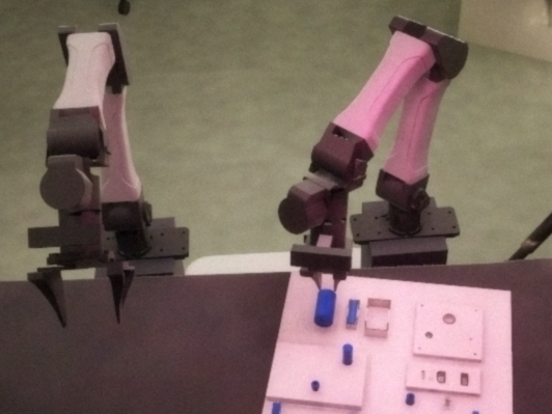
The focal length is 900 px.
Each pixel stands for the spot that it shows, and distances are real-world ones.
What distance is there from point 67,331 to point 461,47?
803 mm

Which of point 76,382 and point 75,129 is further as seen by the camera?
point 76,382

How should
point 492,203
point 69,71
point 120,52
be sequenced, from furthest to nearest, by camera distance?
point 492,203, point 120,52, point 69,71

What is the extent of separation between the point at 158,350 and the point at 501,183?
1617mm

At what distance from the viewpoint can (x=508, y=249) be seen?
2.610 meters

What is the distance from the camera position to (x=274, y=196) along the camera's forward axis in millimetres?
2813

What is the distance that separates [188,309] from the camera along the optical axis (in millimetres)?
1561

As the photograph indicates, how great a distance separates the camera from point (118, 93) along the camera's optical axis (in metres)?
1.456

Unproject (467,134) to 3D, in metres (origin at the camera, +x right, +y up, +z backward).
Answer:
(0.637, 0.242, -2.979)

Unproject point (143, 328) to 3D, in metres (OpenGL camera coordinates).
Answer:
(-0.224, -0.206, -1.537)

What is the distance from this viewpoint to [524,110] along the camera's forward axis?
305.3cm

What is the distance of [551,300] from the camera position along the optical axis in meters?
1.534

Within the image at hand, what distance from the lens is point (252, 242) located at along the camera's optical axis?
268.0 cm

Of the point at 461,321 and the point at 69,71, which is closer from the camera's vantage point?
the point at 69,71

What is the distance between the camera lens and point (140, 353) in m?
1.501

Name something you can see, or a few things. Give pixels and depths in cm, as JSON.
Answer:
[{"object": "white task board", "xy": [437, 323], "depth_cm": 149.3}]

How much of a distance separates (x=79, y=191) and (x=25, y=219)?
172.4 cm

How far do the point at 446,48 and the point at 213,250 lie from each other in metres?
1.413
